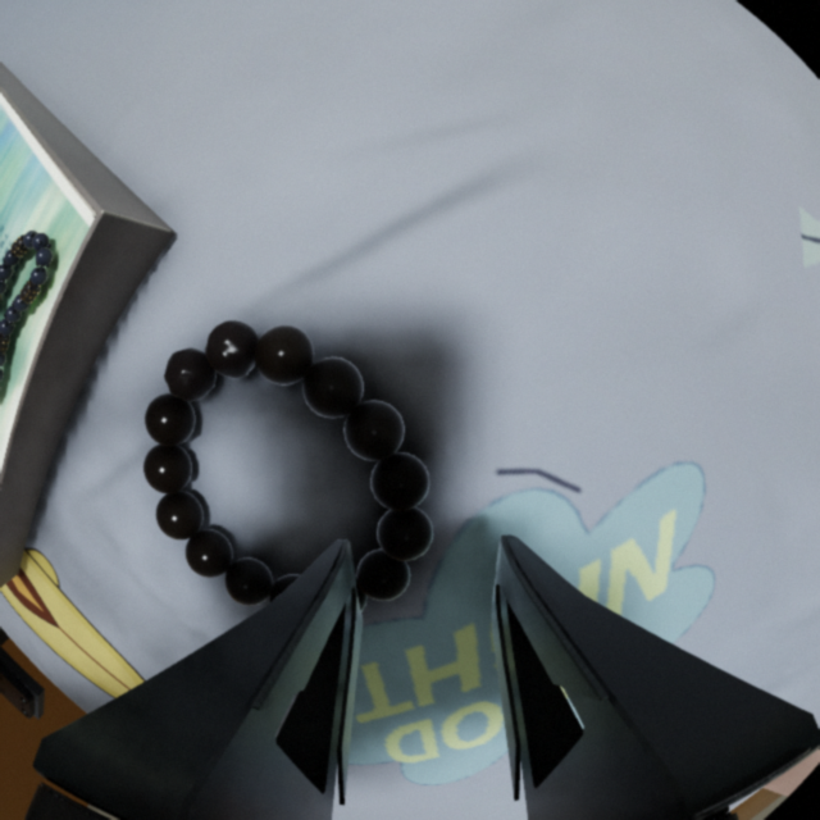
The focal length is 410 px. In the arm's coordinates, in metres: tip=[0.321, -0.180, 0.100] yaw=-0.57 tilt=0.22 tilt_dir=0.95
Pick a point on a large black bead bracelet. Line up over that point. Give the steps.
Large black bead bracelet: pixel (276, 358)
Going straight down, the gripper lands at: (421, 547)
Gap right in the picture: about -0.033 m
Gap up in the picture: about 0.050 m
Picture right, in the arm's axes = (cos(yaw), sin(yaw)) = (cos(-0.57), sin(-0.57)) = (0.842, -0.540)
Picture up, in the arm's axes = (-sin(yaw), cos(yaw)) = (0.540, 0.842)
Move = gap right * picture right + gap up * picture up = -0.033 * (0.842, -0.540) + 0.050 * (0.540, 0.842) = (-0.001, 0.060) m
New position = tip + move = (0.321, -0.180) + (-0.001, 0.060) = (0.320, -0.120) m
Length of the move = sqrt((-0.001)^2 + 0.060^2) = 0.060 m
Lined up to begin with (within 0.02 m)? 0.060 >= 0.02, so no
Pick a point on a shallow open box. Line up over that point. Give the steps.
Shallow open box: pixel (89, 291)
Going straight down, the gripper lands at: (421, 547)
Gap right in the picture: about -0.086 m
Gap up in the picture: about 0.072 m
Picture right, in the arm's axes = (cos(yaw), sin(yaw)) = (cos(-0.57), sin(-0.57)) = (0.842, -0.540)
Picture up, in the arm's axes = (-sin(yaw), cos(yaw)) = (0.540, 0.842)
Move = gap right * picture right + gap up * picture up = -0.086 * (0.842, -0.540) + 0.072 * (0.540, 0.842) = (-0.034, 0.107) m
New position = tip + move = (0.321, -0.180) + (-0.034, 0.107) = (0.287, -0.073) m
Length of the move = sqrt((-0.034)^2 + 0.107^2) = 0.112 m
Lined up to begin with (within 0.02 m)? 0.112 >= 0.02, so no
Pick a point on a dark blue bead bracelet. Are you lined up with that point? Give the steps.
Dark blue bead bracelet: pixel (42, 254)
Going straight down, the gripper lands at: (421, 547)
Gap right in the picture: about -0.124 m
Gap up in the picture: about 0.093 m
Picture right, in the arm's axes = (cos(yaw), sin(yaw)) = (cos(-0.57), sin(-0.57)) = (0.842, -0.540)
Picture up, in the arm's axes = (-sin(yaw), cos(yaw)) = (0.540, 0.842)
Move = gap right * picture right + gap up * picture up = -0.124 * (0.842, -0.540) + 0.093 * (0.540, 0.842) = (-0.054, 0.145) m
New position = tip + move = (0.321, -0.180) + (-0.054, 0.145) = (0.267, -0.035) m
Length of the move = sqrt((-0.054)^2 + 0.145^2) = 0.155 m
Lined up (within 0.02 m)? 0.155 >= 0.02, so no
